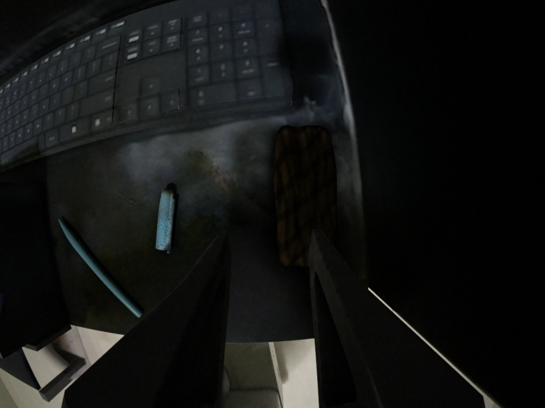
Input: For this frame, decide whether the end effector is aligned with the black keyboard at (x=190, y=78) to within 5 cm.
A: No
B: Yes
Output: A: No
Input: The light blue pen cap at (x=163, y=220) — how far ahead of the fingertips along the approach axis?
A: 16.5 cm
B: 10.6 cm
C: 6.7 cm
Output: C: 6.7 cm
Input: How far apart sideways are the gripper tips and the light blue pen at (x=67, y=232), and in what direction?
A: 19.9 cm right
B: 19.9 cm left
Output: B: 19.9 cm left
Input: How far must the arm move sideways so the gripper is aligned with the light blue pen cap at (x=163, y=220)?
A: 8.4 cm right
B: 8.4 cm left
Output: B: 8.4 cm left
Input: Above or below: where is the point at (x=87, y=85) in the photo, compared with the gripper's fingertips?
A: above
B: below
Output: A: above
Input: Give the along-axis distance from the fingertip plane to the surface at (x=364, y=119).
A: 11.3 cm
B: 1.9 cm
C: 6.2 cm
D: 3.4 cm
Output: A: 11.3 cm
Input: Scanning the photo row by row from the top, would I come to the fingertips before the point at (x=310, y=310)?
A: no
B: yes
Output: B: yes
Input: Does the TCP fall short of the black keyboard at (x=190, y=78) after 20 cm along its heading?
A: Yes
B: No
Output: B: No
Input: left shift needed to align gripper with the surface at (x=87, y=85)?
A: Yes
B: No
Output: A: Yes
